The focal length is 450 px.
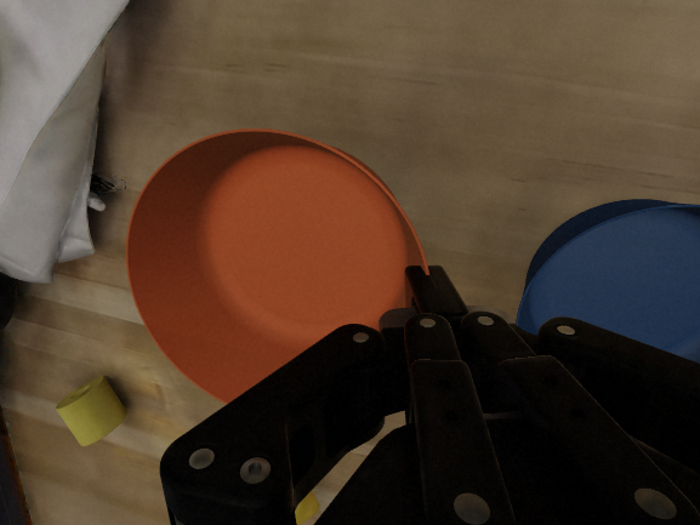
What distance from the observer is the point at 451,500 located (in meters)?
0.068

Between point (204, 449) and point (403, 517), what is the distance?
0.036 metres

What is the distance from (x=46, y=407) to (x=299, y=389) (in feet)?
1.350

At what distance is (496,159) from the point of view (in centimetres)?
23.5

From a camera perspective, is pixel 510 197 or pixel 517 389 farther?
pixel 510 197

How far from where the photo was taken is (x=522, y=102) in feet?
0.729

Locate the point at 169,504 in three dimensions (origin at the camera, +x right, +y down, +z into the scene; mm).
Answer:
(-32, 41, 80)

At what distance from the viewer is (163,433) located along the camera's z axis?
0.376 metres

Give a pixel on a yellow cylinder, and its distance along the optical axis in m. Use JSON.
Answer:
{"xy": [89, 423], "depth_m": 0.338}

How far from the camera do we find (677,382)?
98 millimetres

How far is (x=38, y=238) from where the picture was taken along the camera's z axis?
0.927ft

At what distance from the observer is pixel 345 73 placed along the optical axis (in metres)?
0.233

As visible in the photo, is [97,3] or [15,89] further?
[15,89]

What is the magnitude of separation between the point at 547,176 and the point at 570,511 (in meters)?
0.192

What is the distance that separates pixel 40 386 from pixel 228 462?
0.405 meters

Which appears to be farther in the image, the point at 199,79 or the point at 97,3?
the point at 199,79

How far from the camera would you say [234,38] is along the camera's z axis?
0.778 ft

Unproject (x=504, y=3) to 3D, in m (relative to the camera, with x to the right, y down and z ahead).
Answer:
(0.072, -0.123, 0.206)
